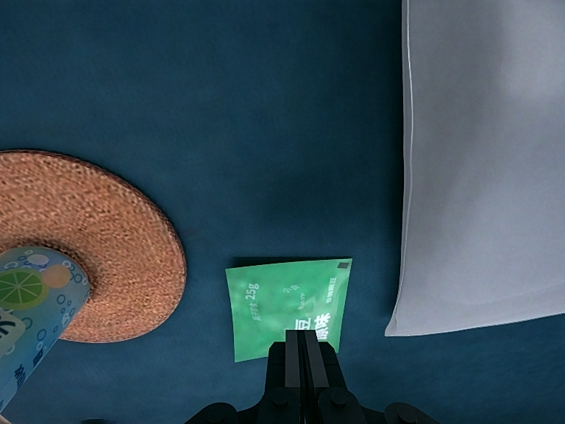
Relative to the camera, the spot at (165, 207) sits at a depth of 172mm.
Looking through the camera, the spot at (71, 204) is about 161mm away.
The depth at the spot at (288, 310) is 207mm.
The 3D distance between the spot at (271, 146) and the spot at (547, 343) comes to 305mm.
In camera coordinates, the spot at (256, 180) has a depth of 165mm.
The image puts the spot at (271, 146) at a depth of 156mm.
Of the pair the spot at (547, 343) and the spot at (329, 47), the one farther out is the spot at (547, 343).
